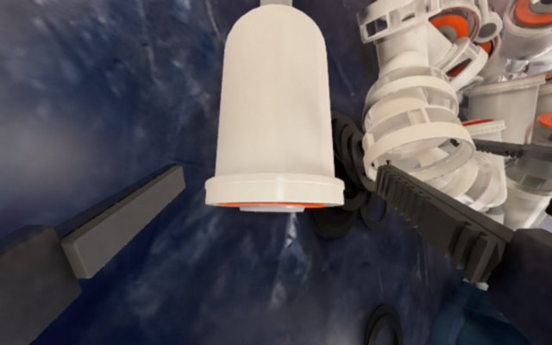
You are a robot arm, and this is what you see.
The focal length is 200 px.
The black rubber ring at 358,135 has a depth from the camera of 212 millimeters.
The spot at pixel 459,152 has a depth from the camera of 180 millimeters.
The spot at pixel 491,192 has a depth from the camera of 215 millimeters.
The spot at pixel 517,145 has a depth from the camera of 182 millimeters.
